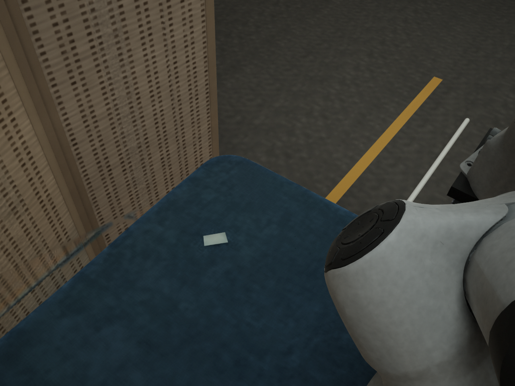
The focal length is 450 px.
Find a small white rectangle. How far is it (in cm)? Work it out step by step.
Position in the image: (214, 239)
Edge pixels: (204, 241), (226, 237)
Size in pixels = sqrt((226 - 204)^2 + (241 - 237)^2) = 22 px
True size: about 3.5 cm
Distance from the camera = focal length * true size / size in pixels = 450 * 3.5 / 22 = 71.6 cm
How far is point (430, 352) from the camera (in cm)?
28.3
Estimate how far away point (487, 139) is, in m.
0.772
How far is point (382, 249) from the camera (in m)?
0.277
